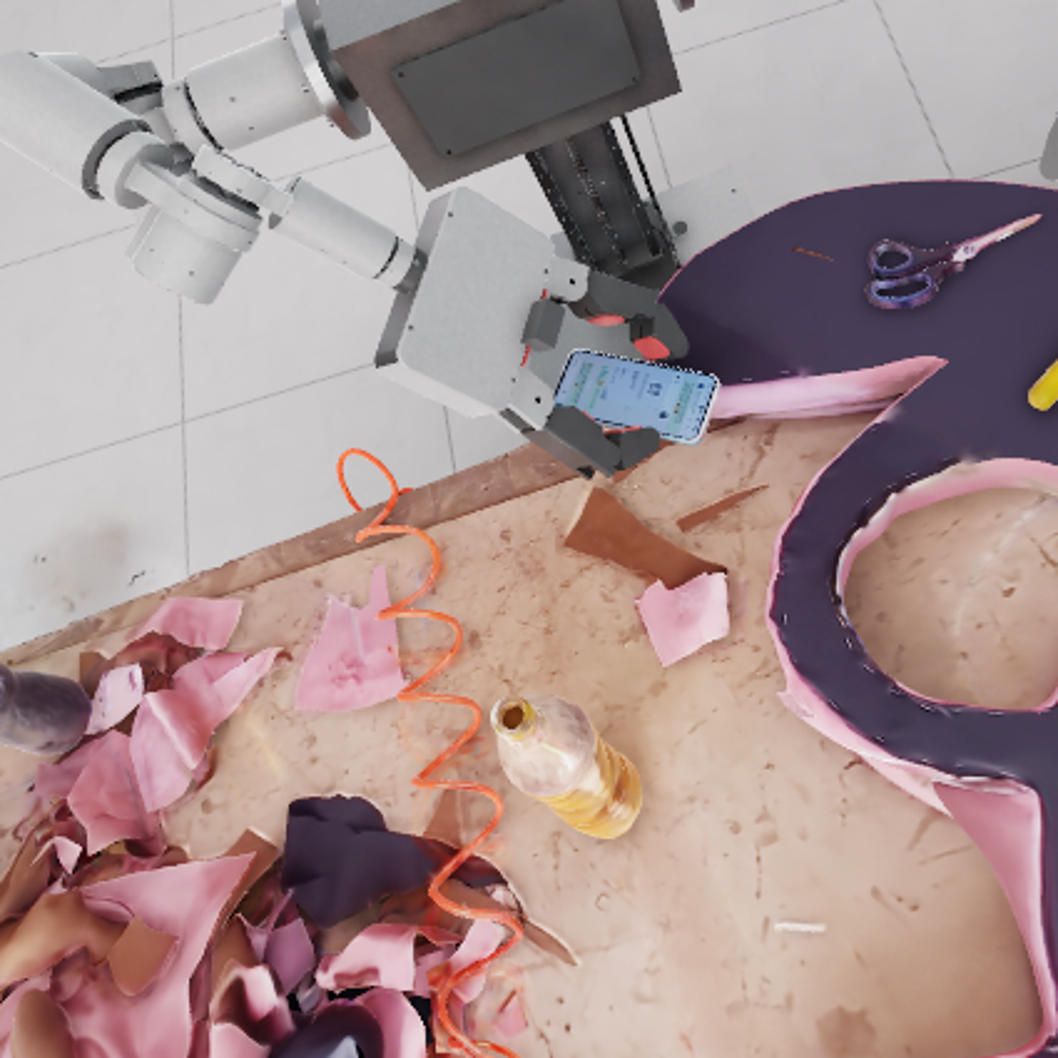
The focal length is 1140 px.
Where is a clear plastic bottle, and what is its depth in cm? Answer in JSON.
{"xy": [553, 770], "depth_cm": 92.7}
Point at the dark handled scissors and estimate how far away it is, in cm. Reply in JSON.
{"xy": [919, 267], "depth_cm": 121.5}
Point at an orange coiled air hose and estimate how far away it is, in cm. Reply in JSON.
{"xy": [434, 765], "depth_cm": 115.6}
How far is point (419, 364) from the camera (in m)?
0.934
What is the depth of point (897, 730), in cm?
102.2
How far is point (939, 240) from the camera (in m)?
1.234
